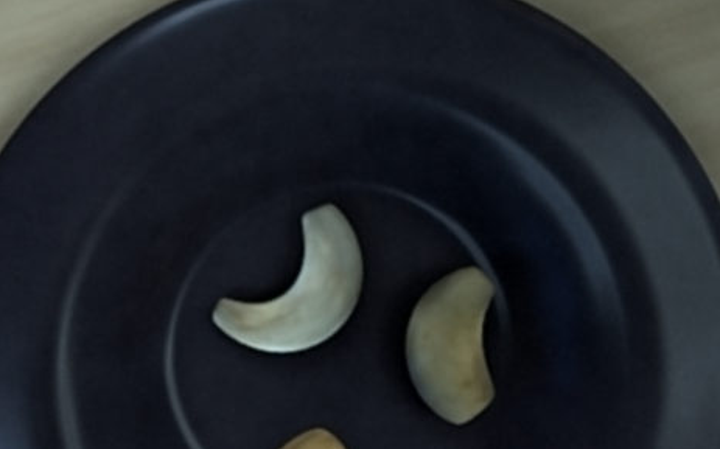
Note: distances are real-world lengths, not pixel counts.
How far is it from the spot at pixel (601, 213) over to the spot at pixel (229, 187)?
=> 5.1 cm.
what's the real distance the spot at pixel (178, 25) to the spot at pixel (447, 80)
=> 3.7 cm.
What's the distance to the spot at pixel (178, 25) from the camera position?
=> 11.0 cm.
Say the depth of the spot at pixel (229, 187).
=> 11.9 cm.
How far off is the spot at pixel (639, 149) from whoever took this picture?
=> 11.9 cm.
How far away from the viewer does the spot at pixel (597, 311) sit?
=> 12.1 cm.
How far from the camera would you say the spot at pixel (601, 213) is?
=> 11.9 cm.
camera to the spot at pixel (615, 294) distance pls
=> 12.0 cm.
